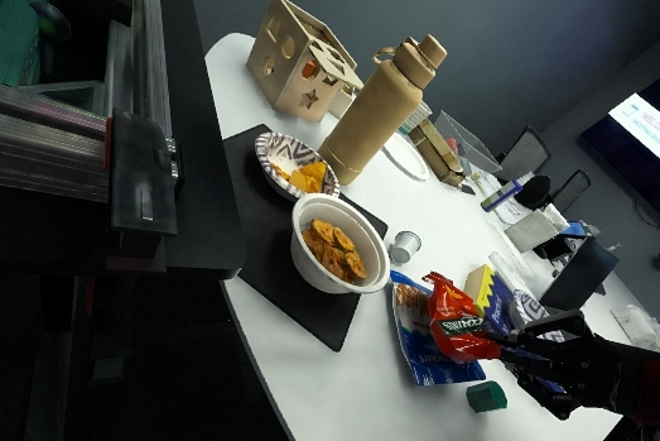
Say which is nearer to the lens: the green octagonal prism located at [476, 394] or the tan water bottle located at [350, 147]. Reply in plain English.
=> The nearer one is the green octagonal prism.
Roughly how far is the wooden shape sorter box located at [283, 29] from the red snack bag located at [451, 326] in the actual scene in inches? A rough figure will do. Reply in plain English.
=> The distance is about 23 inches.
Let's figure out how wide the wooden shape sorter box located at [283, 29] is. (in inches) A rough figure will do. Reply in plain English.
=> My estimate is 8 inches.
